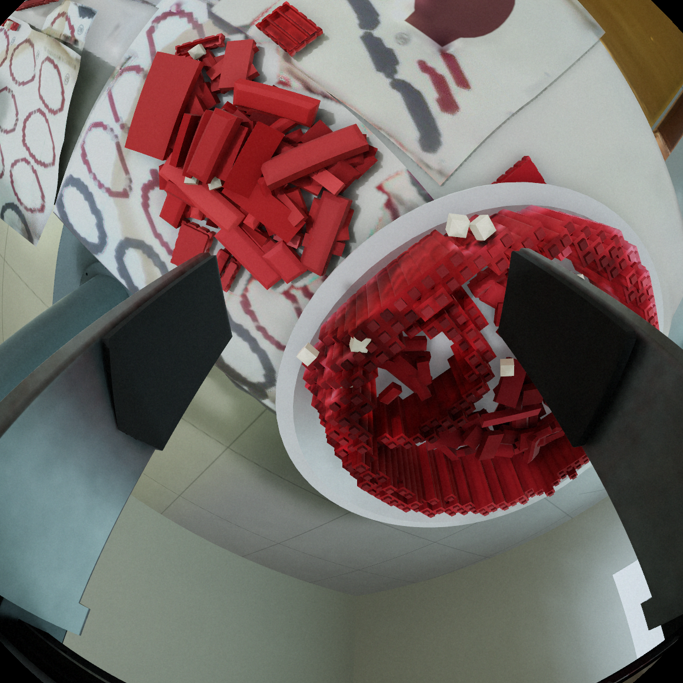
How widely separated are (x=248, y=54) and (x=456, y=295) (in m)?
0.192

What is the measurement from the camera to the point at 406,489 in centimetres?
21.2

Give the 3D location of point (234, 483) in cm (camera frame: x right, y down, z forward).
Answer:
(-63.0, 84.2, 166.3)

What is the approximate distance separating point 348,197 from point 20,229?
1.040ft

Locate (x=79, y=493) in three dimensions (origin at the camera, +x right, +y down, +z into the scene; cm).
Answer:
(-4.2, 2.5, 3.4)

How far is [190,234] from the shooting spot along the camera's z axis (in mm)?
178

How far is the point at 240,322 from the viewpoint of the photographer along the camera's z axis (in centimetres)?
21.7

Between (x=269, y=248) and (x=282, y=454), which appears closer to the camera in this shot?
(x=269, y=248)

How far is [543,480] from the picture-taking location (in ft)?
0.695

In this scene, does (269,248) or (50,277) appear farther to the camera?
(50,277)

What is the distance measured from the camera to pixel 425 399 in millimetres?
225

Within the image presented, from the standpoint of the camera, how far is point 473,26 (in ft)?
0.354

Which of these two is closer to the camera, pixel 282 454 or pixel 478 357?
pixel 478 357

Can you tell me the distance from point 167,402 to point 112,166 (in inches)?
8.24

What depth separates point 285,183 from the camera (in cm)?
15.1

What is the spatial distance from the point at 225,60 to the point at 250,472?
176.3cm

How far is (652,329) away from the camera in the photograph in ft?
0.121
